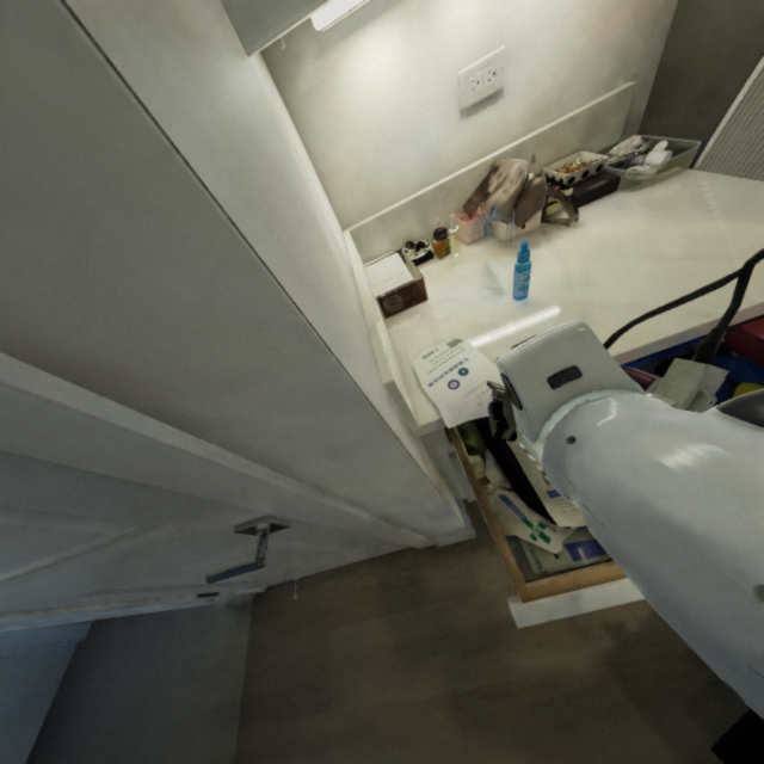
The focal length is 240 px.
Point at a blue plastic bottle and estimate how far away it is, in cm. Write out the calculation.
Pixel: (518, 283)
Edges: (520, 300), (523, 254)
Span in pixels = √((523 − 520)² + (300 − 254)²) = 46 px
True span ≈ 10.0 cm
Distance from the camera = focal length × true span ÷ span in pixels = 240 × 10.0 ÷ 46 = 52.2 cm
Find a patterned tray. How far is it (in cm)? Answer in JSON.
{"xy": [584, 174], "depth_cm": 65.6}
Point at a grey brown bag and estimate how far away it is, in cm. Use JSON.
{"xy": [525, 202], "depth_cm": 59.1}
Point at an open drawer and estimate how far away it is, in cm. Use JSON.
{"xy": [618, 591], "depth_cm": 31.7}
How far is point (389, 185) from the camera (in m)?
0.707
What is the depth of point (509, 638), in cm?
88.0
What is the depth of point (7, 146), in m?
0.085
